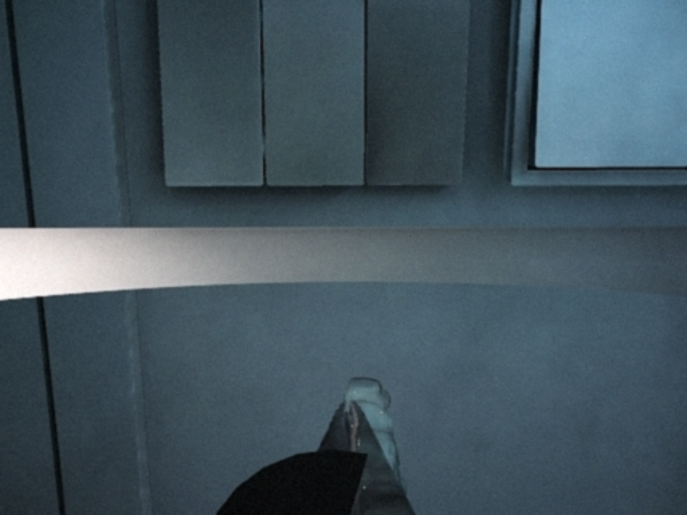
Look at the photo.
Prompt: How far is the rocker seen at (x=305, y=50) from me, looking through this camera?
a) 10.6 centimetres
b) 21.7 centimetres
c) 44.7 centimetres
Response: b) 21.7 centimetres

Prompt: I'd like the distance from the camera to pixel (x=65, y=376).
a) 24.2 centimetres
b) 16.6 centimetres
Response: a) 24.2 centimetres

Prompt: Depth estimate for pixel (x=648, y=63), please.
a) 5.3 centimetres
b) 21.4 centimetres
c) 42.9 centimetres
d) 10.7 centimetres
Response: b) 21.4 centimetres

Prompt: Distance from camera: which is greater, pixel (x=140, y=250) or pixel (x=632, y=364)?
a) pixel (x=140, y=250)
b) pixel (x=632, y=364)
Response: b) pixel (x=632, y=364)

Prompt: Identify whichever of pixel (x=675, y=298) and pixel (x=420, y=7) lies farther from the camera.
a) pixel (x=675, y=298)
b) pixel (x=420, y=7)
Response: a) pixel (x=675, y=298)

